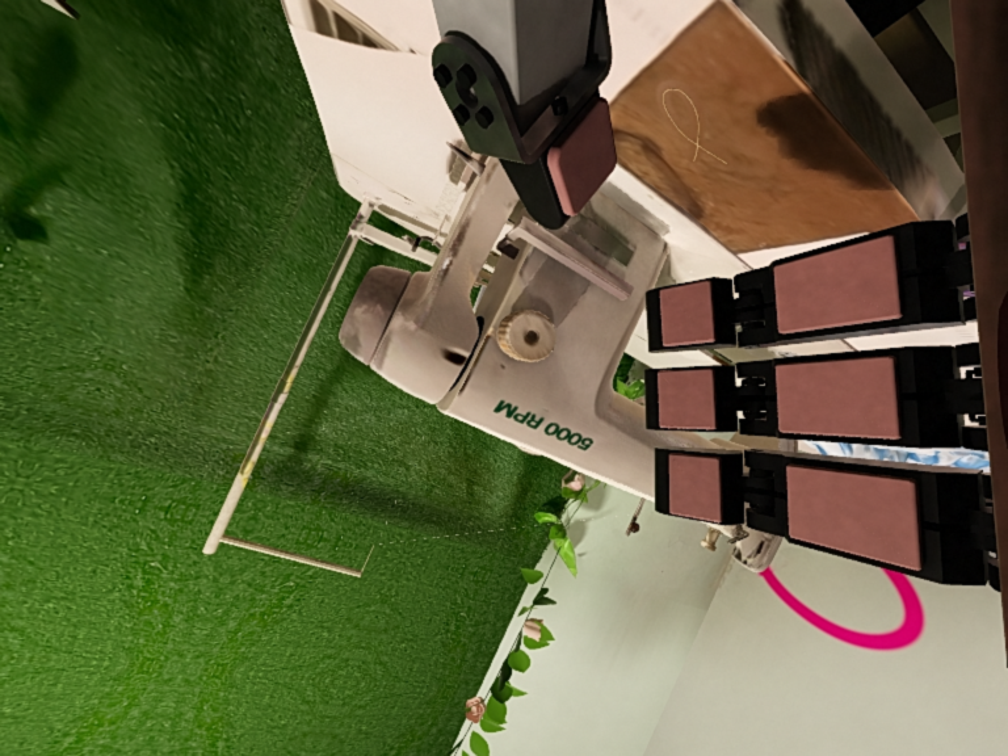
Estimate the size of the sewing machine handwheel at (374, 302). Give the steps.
True size ≈ 7.4 cm
Edge pixels: (350, 354), (391, 268)
Size in the image = √((391 - 350)² + (354 - 268)²) = 95 px
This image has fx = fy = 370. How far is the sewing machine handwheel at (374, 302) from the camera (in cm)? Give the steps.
Distance = focal length × true size / size in the image = 370 × 7.4 / 95 = 28.8 cm
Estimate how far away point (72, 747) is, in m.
0.660
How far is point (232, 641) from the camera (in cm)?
70.9
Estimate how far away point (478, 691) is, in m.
0.923
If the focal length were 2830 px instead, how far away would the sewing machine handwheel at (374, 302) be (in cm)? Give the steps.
Distance = focal length × true size / size in the image = 2830 × 7.4 / 95 = 220.4 cm
